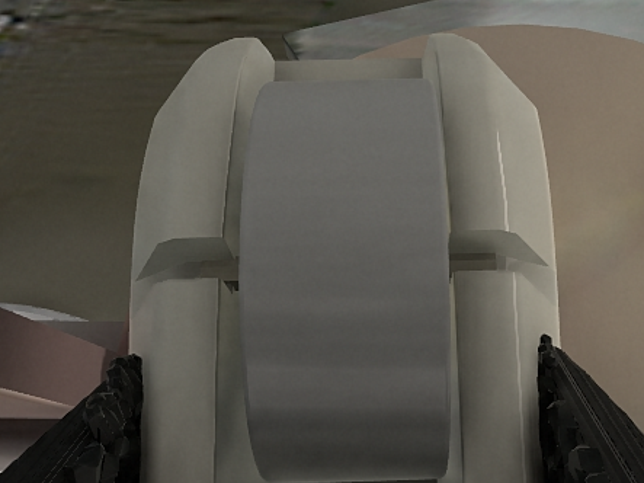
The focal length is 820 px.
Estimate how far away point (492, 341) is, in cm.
8.0
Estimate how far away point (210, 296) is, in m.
0.081
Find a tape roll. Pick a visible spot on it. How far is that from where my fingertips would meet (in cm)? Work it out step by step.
Where the fingertips would meet: pixel (348, 386), depth ≈ 9.6 cm
Tape roll: pixel (361, 409), depth ≈ 7.1 cm
Ahead = object depth - fingertip depth = 7.1 - 9.6 = -2.5 cm
Right of the fingertips ≈ 0.3 cm
Down from the fingertips ≈ -0.5 cm
Total distance = √(ahead² + right² + down²) = √((-2.5)² + 0.3² + (-0.5)²) = 2.6 cm
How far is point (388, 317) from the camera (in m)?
0.069
